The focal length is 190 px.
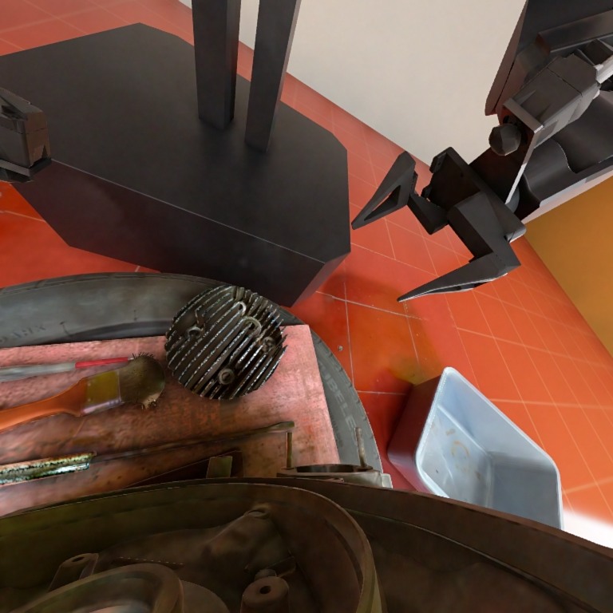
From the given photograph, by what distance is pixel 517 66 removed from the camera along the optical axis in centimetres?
25.8

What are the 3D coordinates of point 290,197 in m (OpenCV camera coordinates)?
(-0.034, -0.235, 0.404)

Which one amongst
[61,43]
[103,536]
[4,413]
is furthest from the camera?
[61,43]

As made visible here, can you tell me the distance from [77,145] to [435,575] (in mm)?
530

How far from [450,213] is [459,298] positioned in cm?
109.8

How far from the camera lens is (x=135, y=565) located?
0.238 ft

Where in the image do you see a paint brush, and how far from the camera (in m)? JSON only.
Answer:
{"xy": [148, 377], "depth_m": 0.176}

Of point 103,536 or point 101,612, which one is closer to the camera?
point 101,612

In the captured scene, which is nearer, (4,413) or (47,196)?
(4,413)

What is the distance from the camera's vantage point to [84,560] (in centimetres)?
8.1

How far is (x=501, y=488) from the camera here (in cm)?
52.1

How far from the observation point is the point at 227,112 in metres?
0.40

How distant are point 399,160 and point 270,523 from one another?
0.975ft

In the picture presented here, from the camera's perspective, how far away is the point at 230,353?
0.22 m

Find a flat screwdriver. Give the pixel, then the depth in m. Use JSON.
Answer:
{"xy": [84, 464], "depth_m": 0.153}

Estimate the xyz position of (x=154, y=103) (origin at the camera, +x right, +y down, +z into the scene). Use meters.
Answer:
(-0.292, -0.389, 0.359)

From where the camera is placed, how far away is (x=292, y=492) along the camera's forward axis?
0.359 feet

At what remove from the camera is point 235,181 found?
1.172ft

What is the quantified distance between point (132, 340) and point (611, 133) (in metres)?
0.45
